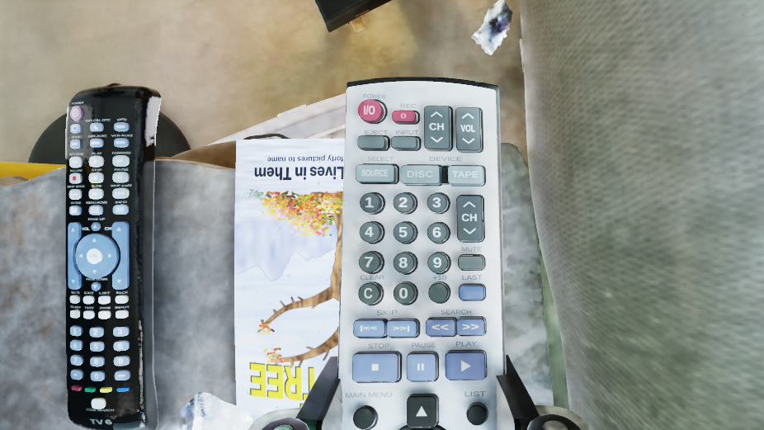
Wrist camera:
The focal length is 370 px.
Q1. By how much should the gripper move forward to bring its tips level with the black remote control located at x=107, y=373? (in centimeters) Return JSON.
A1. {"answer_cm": 8.9}

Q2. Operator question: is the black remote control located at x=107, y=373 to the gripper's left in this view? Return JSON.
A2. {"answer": true}

